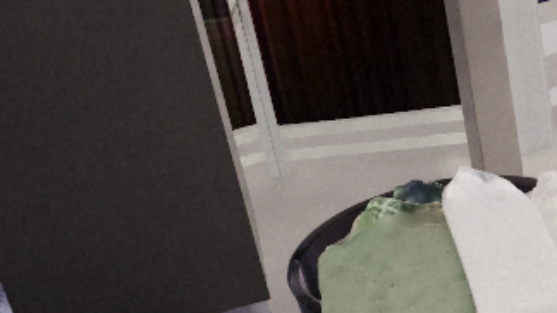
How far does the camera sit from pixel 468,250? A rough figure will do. ~62 cm.
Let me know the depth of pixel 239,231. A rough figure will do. ~56 cm.
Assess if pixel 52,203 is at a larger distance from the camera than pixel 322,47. No.
